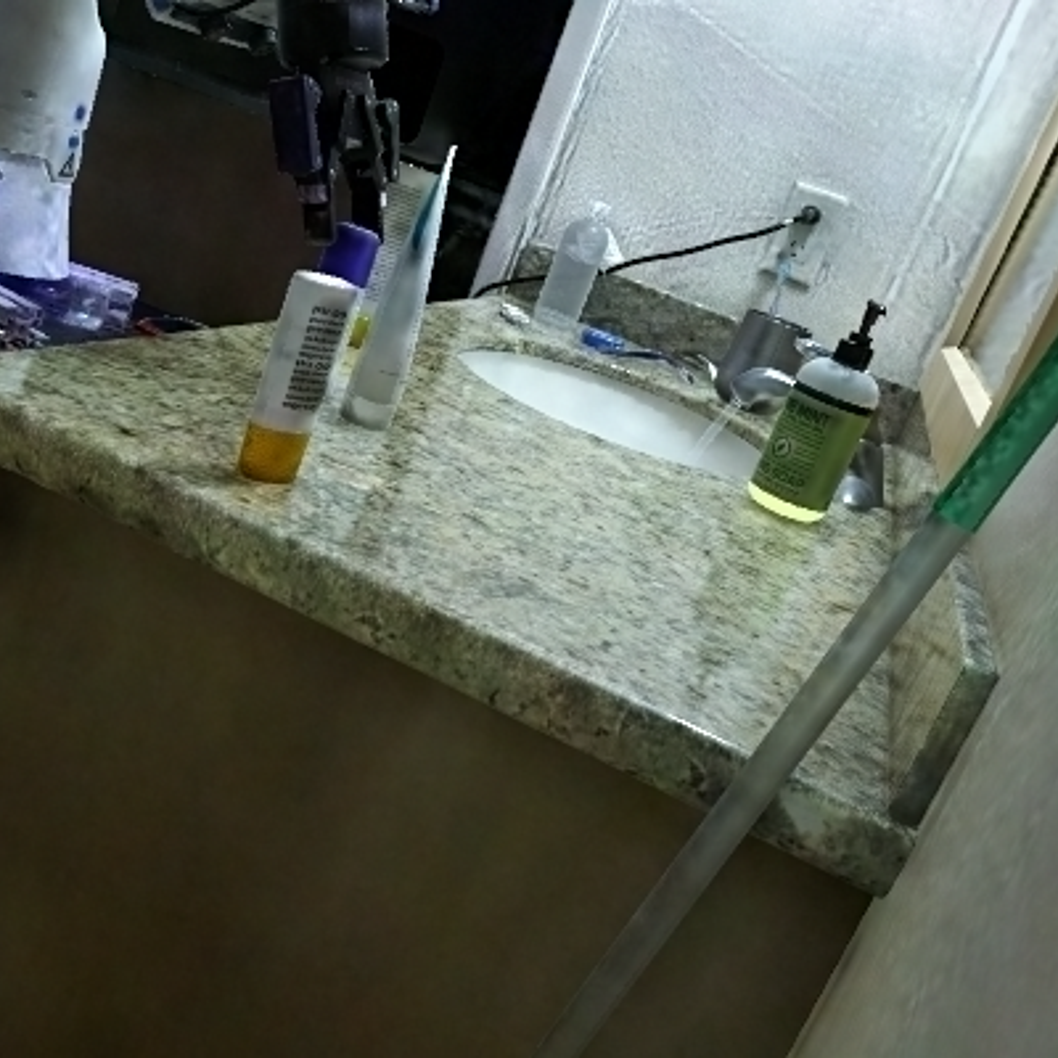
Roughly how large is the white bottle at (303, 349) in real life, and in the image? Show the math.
Actual size ≈ 8.7 cm
Edges: (277, 430), (329, 275)
Apparent size = √((329 − 277)² + (430 − 275)²) = 163 px
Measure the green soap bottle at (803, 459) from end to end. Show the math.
Actual size ≈ 12.7 cm
Edges: (779, 512), (847, 367)
Apparent size = √((847 − 779)² + (512 − 367)²) = 160 px
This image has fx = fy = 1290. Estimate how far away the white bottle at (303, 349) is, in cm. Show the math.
Distance from the camera = focal length × actual size / apparent size = 1290 × 8.7 / 163 = 68.9 cm
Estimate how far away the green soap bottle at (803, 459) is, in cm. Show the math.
Distance from the camera = focal length × actual size / apparent size = 1290 × 12.7 / 160 = 102.4 cm
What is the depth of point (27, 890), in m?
0.79
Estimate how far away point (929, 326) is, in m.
1.62
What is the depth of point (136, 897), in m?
0.76
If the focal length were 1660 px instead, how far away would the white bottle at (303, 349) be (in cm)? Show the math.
Distance from the camera = focal length × actual size / apparent size = 1660 × 8.7 / 163 = 88.6 cm
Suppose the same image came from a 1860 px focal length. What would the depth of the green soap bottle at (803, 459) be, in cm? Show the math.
Distance from the camera = focal length × actual size / apparent size = 1860 × 12.7 / 160 = 147.6 cm
